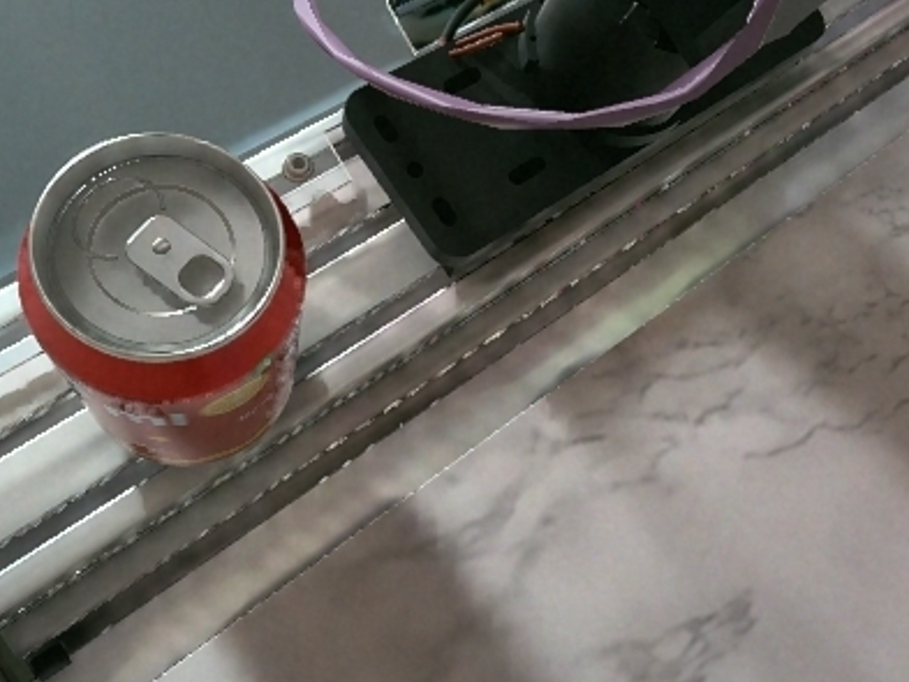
Is the breadth of the red soda can at x=200, y=354 smaller than 5.4 inches?
yes
Could you estimate how far the red soda can at x=200, y=354 is from the camera (inches)?
8.5
